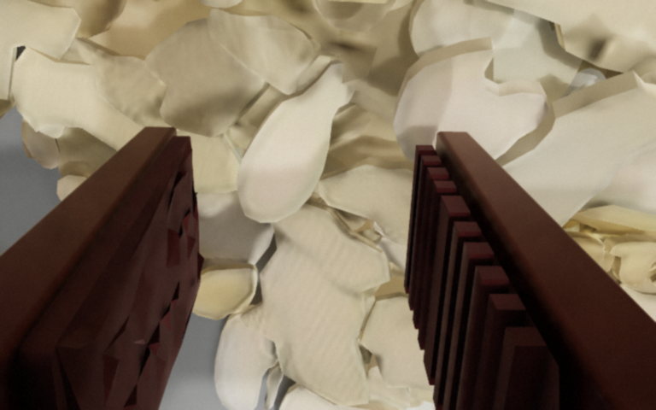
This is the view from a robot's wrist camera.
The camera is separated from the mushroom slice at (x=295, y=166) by 117 mm.
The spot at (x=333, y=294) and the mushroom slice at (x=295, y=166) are 49 mm apart.
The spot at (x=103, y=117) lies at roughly 140 mm from the camera.
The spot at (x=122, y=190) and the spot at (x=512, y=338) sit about 37 mm from each other.
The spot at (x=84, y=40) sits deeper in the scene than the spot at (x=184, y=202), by 68 mm.
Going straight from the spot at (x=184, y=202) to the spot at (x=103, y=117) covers 81 mm.
